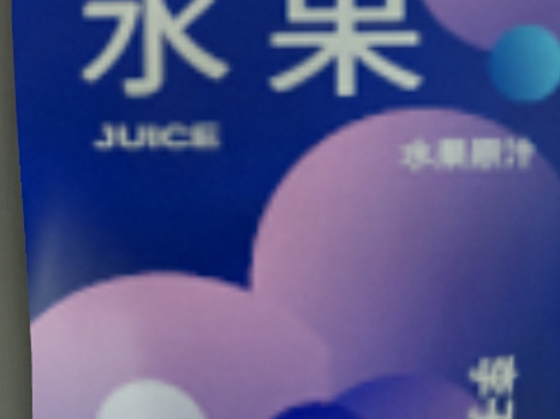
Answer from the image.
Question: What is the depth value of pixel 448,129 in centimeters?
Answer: around 9.6 cm

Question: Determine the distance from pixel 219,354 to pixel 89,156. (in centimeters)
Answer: around 2.7 cm

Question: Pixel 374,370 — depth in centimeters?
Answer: around 9.6 cm

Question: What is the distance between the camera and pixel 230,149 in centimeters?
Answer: around 9.6 cm

